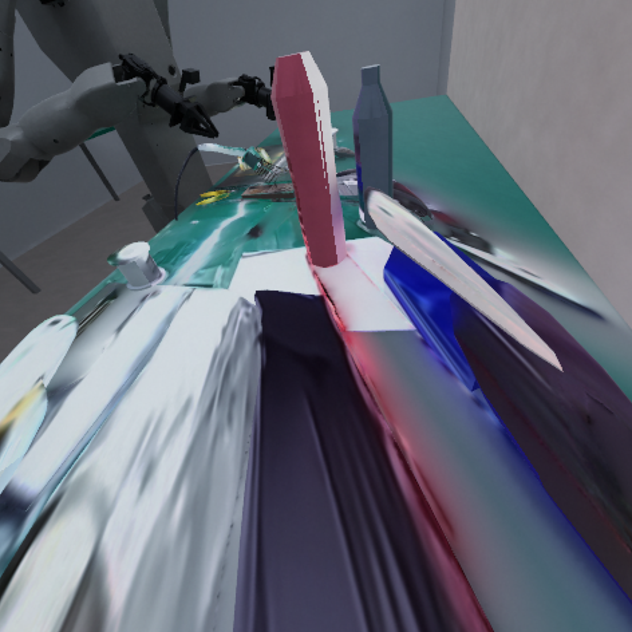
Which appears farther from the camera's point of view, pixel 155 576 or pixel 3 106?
pixel 3 106

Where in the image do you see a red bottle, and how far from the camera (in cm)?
[312, 186], 42.0 cm

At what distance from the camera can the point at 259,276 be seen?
536mm

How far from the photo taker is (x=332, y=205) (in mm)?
445

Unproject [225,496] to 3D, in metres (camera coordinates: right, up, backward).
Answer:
(-0.079, -0.161, -0.267)

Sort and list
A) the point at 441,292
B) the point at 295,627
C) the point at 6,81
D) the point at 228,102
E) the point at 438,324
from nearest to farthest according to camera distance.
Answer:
the point at 295,627
the point at 438,324
the point at 441,292
the point at 6,81
the point at 228,102

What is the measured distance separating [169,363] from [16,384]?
7.07 inches

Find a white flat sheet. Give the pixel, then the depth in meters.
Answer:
[338, 284], 0.478 meters

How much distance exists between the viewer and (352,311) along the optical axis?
16.75 inches

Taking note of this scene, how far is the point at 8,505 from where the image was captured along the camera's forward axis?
0.313 metres

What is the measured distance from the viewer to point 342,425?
11.54 inches

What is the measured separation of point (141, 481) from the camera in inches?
11.51

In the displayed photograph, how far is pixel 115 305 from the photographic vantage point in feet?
1.813

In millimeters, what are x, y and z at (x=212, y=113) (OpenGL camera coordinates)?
(-394, 791, -1170)

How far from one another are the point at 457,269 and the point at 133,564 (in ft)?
1.201

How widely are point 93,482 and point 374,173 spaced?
0.564 m

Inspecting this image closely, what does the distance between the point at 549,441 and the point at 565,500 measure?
39 mm

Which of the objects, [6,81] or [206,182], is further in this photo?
[206,182]

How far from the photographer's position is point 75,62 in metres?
0.932

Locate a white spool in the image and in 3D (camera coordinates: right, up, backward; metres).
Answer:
(130, 265), at (-0.331, 0.092, -0.549)
